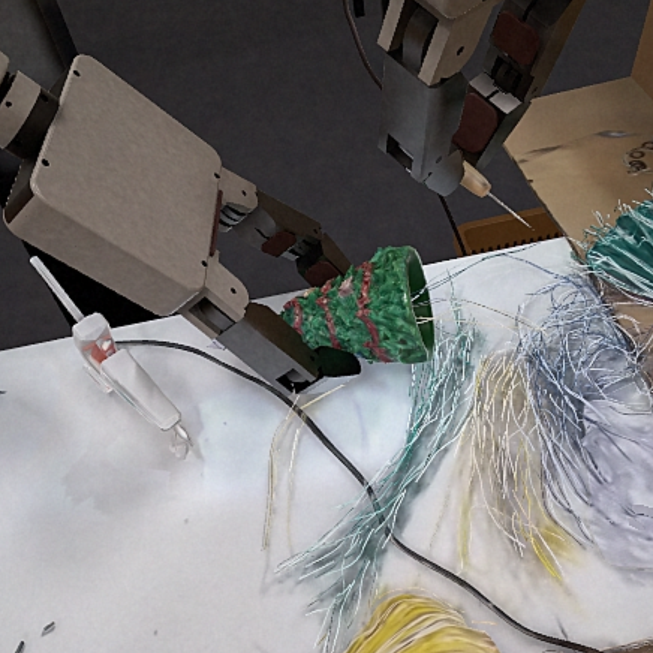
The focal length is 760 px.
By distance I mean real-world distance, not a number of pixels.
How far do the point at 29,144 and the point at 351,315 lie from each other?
261 millimetres

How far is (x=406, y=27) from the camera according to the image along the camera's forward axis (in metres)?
0.374

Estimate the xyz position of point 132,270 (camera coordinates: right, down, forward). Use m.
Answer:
(-0.126, -0.035, 0.512)

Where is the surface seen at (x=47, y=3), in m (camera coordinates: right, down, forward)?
(-0.293, -0.337, 0.859)

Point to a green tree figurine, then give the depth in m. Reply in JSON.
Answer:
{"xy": [396, 292], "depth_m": 0.602}

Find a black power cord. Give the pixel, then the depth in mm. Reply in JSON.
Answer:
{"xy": [551, 640], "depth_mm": 480}

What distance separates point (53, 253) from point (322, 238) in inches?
10.01

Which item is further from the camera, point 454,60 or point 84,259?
point 84,259

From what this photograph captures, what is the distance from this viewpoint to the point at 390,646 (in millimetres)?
483

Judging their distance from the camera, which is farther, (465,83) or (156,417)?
(156,417)

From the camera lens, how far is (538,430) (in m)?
0.599

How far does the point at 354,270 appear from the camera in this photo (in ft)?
2.154

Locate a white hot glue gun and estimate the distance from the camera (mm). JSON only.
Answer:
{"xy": [119, 378], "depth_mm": 614}

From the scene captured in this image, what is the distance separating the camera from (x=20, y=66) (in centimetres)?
84.1

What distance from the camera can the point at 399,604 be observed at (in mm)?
512

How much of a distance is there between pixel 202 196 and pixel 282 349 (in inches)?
5.04

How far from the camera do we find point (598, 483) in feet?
1.860

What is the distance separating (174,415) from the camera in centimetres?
61.8

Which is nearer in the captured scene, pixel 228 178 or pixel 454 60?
pixel 454 60

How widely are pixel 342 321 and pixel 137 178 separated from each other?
193 mm
